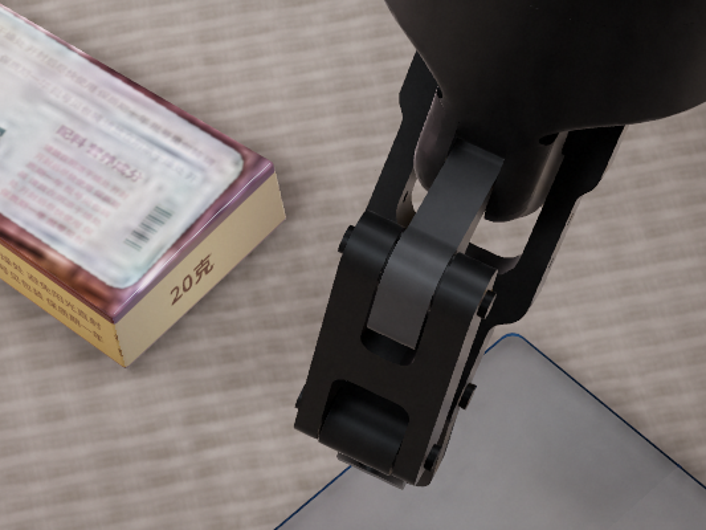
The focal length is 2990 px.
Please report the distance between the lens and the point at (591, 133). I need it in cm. 52.3 centimetres
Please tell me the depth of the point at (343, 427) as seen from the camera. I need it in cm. 53.1 centimetres
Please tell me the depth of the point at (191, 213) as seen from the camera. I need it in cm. 71.8 centimetres
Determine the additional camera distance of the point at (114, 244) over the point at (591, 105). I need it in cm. 22.6 centimetres
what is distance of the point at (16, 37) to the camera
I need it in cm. 75.1 centimetres
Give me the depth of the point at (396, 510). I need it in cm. 69.2 centimetres
